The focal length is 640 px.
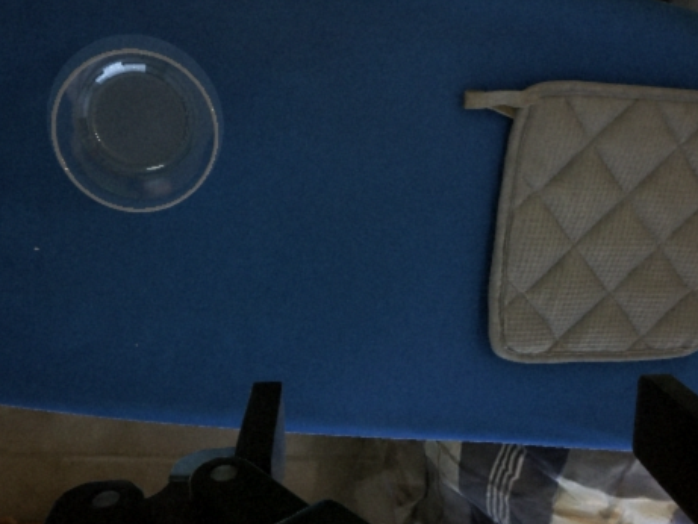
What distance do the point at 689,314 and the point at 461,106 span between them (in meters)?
0.259

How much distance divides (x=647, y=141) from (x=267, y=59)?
0.273m

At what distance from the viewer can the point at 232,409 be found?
450 millimetres

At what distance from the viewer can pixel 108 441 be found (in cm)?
144.4

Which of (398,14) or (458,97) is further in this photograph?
(458,97)

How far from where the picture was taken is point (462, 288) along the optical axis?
46.7 centimetres

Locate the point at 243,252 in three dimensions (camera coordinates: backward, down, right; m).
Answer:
(-0.415, -0.006, -0.070)

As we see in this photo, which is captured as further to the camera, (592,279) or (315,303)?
(592,279)

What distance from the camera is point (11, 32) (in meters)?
0.342

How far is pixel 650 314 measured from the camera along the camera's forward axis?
504 millimetres

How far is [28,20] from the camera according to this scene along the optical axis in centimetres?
34.3

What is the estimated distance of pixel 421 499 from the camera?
120.8 centimetres

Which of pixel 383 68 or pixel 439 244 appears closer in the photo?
pixel 383 68

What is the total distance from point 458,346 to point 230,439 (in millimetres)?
1162

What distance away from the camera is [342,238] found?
431 millimetres

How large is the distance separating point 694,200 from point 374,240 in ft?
0.813

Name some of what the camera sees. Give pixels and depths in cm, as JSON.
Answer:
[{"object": "clear glass cup", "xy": [135, 121], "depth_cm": 36.6}, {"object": "quilted pot holder", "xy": [613, 262], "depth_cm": 48.1}]

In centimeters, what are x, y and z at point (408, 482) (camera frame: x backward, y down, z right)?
(-123.1, 42.6, 11.4)
